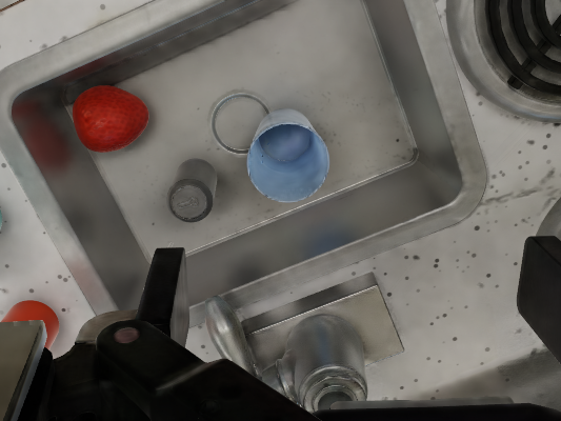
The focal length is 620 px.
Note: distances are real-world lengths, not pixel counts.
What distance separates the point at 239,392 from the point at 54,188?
30.5 cm

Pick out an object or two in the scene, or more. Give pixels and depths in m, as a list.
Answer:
- blue cup [284,175]: 0.405 m
- red rounded fruit [101,109]: 0.376 m
- dark gray cylinder [184,206]: 0.380 m

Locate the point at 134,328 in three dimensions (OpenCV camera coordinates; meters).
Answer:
(-0.026, 0.021, 0.112)

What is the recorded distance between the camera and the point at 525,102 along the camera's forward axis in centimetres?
34.3

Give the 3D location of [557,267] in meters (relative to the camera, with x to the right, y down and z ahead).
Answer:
(0.062, 0.013, 0.142)

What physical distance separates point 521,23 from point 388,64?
9.8 centimetres

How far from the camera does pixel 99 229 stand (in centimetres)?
39.8

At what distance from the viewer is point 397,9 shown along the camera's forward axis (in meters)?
0.35

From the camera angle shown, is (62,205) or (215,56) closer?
(62,205)

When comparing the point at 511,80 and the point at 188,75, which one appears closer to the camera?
the point at 511,80

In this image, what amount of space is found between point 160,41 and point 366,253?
18.5 cm

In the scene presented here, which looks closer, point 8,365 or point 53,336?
point 8,365

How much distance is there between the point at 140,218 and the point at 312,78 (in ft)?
0.50

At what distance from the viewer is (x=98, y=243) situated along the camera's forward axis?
39.2 centimetres

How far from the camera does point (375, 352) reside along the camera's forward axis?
1.268 ft

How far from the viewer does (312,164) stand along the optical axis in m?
0.40

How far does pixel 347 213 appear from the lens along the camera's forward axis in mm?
411

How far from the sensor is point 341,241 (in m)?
0.39
